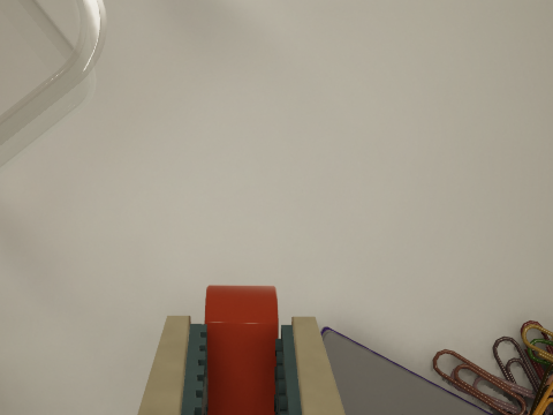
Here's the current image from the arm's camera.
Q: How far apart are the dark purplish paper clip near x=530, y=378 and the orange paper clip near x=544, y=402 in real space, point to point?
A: 1.0 cm
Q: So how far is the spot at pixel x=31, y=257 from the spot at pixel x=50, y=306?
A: 1.6 cm
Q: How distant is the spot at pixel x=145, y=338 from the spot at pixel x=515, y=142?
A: 12.5 cm
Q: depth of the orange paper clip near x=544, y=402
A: 23.2 cm
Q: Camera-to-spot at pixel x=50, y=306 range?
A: 24.1 cm
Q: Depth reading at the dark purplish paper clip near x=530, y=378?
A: 24.0 cm
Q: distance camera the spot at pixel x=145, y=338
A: 24.0 cm
